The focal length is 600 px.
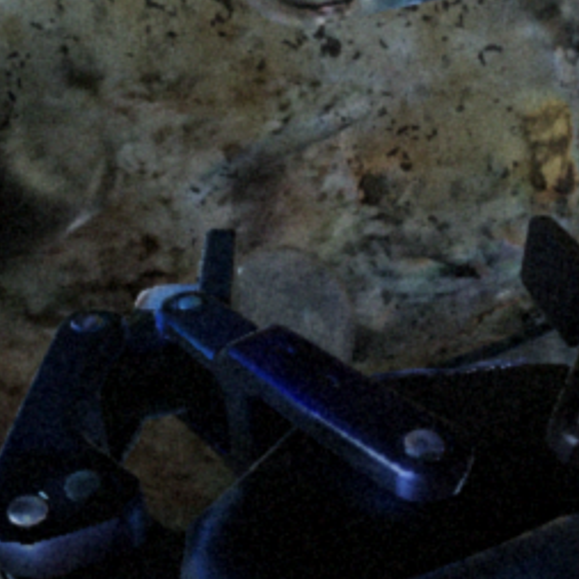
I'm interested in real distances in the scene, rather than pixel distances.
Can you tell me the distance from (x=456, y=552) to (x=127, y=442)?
7.0 cm

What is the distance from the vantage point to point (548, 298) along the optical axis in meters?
0.148

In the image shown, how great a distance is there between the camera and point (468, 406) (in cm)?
9.0

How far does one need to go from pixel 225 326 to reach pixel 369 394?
34 mm

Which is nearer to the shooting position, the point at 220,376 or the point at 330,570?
the point at 330,570

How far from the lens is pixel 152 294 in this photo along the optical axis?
129 mm

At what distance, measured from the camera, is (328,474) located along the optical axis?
0.258 feet

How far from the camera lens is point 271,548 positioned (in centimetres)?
6.8

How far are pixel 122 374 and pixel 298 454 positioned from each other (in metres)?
0.042

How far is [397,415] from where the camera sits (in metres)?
0.079

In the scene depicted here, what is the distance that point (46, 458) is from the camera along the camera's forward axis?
0.077 m

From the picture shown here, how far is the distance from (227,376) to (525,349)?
0.372m

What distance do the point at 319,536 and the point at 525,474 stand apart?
2.9 cm

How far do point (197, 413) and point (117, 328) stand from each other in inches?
1.01

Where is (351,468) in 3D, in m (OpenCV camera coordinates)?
(0.008, 0.024, 0.079)

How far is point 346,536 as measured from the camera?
2.72 inches

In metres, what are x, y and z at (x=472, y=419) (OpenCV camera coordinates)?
(0.027, 0.020, 0.087)

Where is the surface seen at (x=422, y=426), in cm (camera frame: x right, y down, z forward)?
(1.7, 1.8, 7.7)

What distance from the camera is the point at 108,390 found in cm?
10.9

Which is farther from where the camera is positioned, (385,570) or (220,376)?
(220,376)
